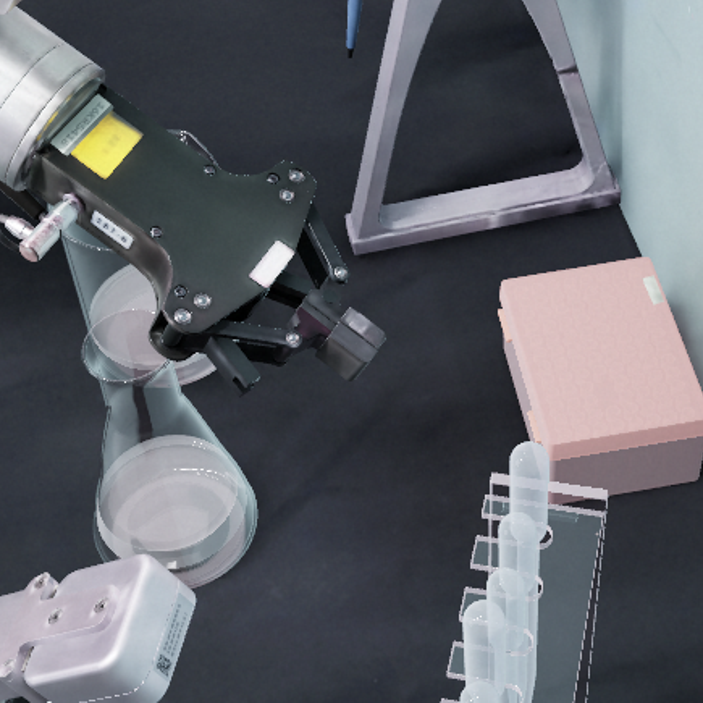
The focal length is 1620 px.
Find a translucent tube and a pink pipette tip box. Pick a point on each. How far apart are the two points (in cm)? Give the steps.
Translucent tube: at (529, 459), depth ≈ 57.4 cm
Pink pipette tip box: at (595, 422), depth ≈ 80.6 cm
Offset across the image ≈ 5.9 cm
Depth offset = 80.6 - 57.4 = 23.2 cm
Straight-line distance = sqrt(offset across the image^2 + depth offset^2) = sqrt(5.9^2 + 23.2^2) = 23.9 cm
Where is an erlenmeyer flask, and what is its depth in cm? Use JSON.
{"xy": [159, 474], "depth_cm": 77.0}
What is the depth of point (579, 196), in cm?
97.1
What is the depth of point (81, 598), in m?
0.494
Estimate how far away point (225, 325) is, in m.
0.588
